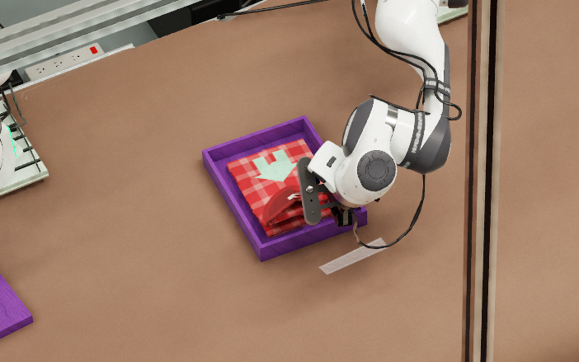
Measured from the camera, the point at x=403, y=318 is 436cm away.
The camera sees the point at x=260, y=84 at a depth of 480cm.
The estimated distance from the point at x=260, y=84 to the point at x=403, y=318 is 68cm.
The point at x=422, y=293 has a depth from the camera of 440cm.
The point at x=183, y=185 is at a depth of 461cm.
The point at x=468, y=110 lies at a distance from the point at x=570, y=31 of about 130cm.
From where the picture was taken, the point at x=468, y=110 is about 361cm away.
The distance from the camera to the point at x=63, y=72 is 484cm.
